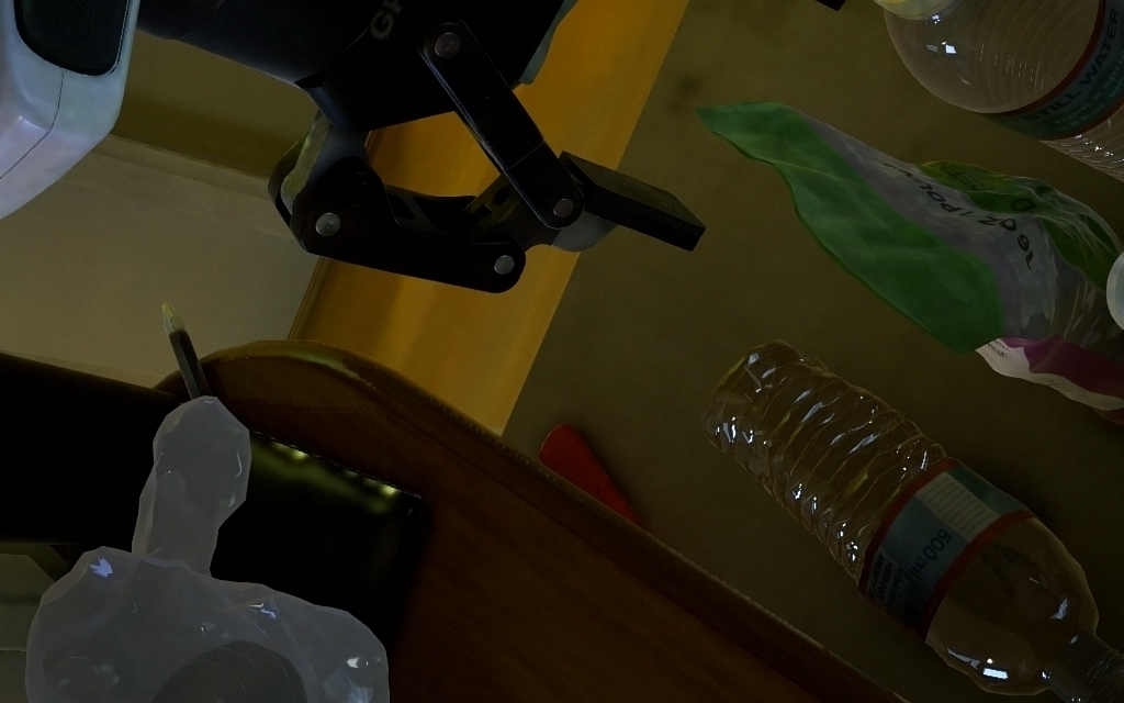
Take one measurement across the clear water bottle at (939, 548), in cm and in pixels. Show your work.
Actual span ≈ 18.7 cm
Opposite edges: (722, 377), (1120, 690)
Span in pixels = √((1120 - 722)² + (690 - 377)²) = 506 px
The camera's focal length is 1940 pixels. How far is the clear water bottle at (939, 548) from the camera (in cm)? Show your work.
Distance from the camera = focal length × actual span / span in pixels = 1940 × 18.7 / 506 = 71.7 cm
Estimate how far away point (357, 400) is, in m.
0.741
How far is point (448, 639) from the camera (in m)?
0.691
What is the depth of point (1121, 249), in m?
0.623
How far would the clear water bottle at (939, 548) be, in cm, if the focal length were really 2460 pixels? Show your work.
Distance from the camera = focal length × actual span / span in pixels = 2460 × 18.7 / 506 = 90.9 cm
